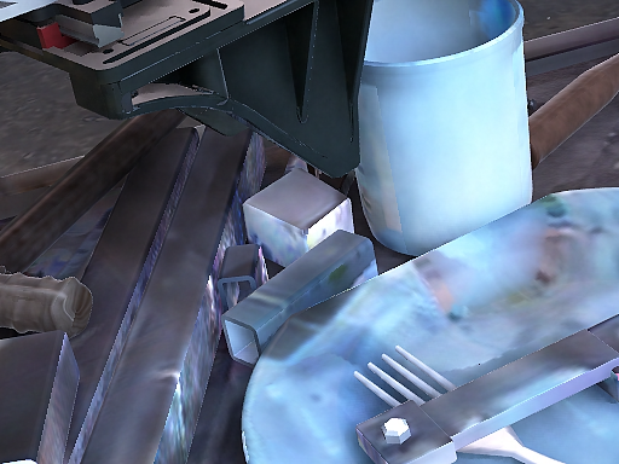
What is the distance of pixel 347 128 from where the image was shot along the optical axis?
42.3cm

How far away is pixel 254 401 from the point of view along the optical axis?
1.289 feet

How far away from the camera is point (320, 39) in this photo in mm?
401

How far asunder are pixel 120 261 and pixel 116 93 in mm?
140

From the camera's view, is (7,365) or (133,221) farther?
(133,221)

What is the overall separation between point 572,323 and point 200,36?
0.163 meters

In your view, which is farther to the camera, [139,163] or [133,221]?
[139,163]

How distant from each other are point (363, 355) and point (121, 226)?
0.410 ft

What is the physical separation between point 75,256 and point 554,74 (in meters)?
0.242

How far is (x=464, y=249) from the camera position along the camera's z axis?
1.484 feet

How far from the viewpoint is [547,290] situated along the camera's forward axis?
1.439 feet

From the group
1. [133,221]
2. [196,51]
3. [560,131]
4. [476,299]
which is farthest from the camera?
[560,131]

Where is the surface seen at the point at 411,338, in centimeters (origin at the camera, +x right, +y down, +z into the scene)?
(3.5, 3.6, 42.6)

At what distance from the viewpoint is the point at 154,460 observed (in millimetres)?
364

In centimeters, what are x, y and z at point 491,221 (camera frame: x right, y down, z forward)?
(6.8, -0.4, 46.4)

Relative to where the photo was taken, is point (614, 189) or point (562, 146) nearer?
point (614, 189)

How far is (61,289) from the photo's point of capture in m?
0.416

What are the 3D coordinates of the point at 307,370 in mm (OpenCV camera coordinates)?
(-1, 45, 406)

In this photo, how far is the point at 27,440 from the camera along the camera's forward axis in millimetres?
348

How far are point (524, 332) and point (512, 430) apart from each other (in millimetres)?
53

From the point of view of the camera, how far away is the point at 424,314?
1.422 feet

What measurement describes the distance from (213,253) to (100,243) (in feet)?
0.161

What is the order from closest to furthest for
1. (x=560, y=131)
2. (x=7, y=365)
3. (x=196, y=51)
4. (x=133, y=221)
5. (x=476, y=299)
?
(x=196, y=51)
(x=7, y=365)
(x=476, y=299)
(x=133, y=221)
(x=560, y=131)
